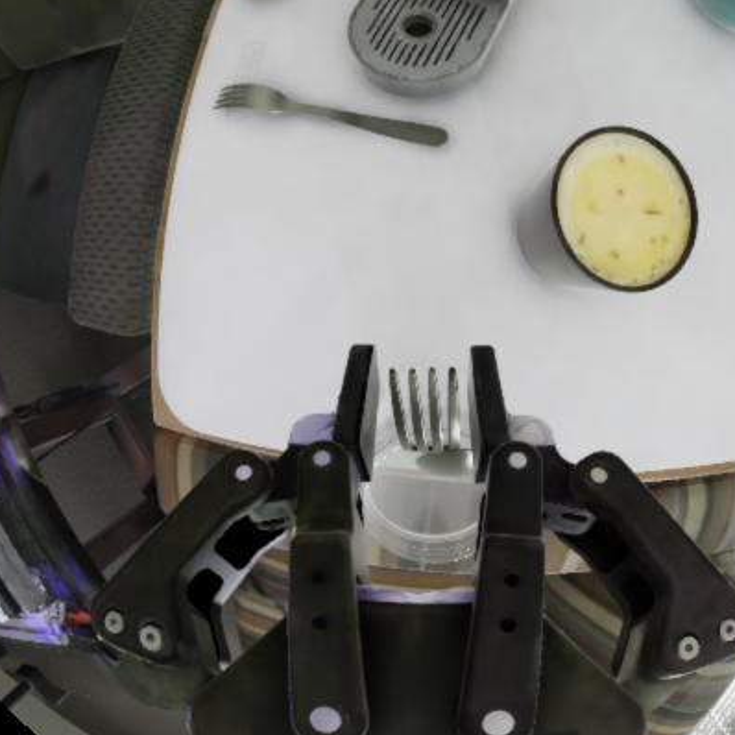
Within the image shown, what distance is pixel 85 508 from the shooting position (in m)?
1.29

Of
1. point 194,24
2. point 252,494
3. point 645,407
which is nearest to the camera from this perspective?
point 252,494

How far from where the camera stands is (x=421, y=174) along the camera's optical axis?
271 mm

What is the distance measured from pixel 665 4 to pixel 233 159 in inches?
16.82

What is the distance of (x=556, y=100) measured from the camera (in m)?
0.24

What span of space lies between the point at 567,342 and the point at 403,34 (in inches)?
10.22

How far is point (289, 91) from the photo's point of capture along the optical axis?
10.76 inches

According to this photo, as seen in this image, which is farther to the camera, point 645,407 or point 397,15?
point 645,407

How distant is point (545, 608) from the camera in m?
0.48

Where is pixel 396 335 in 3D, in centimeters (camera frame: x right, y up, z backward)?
(2.1, 2.3, -29.7)

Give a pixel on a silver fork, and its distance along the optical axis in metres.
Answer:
(436,410), 0.128 metres

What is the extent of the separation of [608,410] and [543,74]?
27.2 centimetres

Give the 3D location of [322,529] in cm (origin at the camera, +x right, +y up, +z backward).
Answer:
(-1.0, -3.3, -8.1)

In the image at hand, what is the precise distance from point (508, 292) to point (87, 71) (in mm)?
868

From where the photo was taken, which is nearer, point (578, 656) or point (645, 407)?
point (578, 656)

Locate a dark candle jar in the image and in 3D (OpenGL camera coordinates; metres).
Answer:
(597, 192), at (0.115, 0.085, -0.171)

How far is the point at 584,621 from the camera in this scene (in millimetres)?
409

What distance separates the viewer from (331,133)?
0.903 feet

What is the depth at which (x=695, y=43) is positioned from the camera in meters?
0.20
